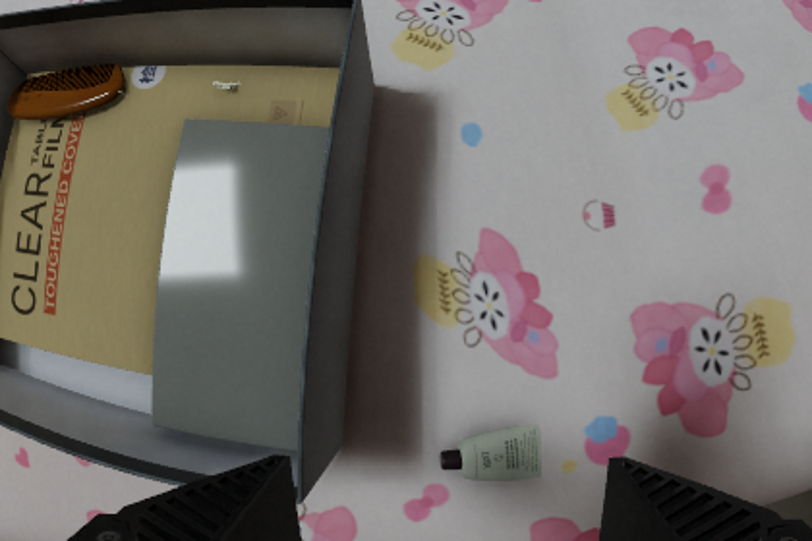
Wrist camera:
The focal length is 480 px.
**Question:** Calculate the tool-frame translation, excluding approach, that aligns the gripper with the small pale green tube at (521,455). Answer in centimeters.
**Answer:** Right by 4 cm / down by 6 cm.

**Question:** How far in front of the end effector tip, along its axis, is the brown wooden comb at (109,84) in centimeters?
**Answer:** ~13 cm.

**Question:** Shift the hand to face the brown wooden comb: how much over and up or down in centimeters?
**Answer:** Left by 23 cm / up by 17 cm.

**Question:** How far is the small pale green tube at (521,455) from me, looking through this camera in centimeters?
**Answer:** ~26 cm.

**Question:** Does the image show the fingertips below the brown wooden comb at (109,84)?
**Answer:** Yes.

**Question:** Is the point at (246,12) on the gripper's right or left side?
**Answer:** Left.

